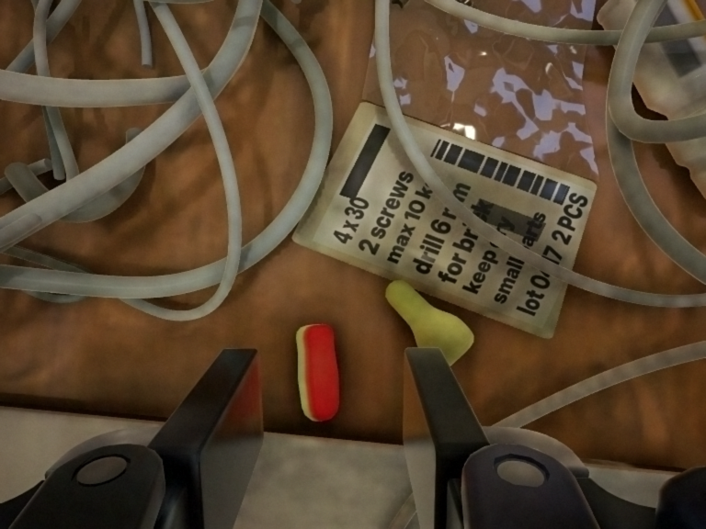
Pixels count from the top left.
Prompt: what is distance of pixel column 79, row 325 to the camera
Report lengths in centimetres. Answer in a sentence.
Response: The estimated depth of pixel column 79, row 325 from the camera is 14.0 centimeters.

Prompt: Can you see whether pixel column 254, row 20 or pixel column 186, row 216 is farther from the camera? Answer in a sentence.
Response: Depth comparison of pixel column 254, row 20 and pixel column 186, row 216: the farther is pixel column 186, row 216.

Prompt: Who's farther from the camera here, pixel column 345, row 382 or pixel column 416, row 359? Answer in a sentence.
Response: Of pixel column 345, row 382 and pixel column 416, row 359, the one sitting further away is pixel column 345, row 382.

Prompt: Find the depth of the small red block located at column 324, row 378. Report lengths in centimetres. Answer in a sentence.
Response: From the viewpoint of this photo, the small red block located at column 324, row 378 is 12.5 centimeters away.

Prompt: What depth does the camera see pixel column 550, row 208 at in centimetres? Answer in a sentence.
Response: In this image, the depth of pixel column 550, row 208 is roughly 13.3 centimeters.

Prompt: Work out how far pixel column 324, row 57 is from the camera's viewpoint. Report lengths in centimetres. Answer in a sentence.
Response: The z-distance from the camera to pixel column 324, row 57 is 14.3 centimeters.

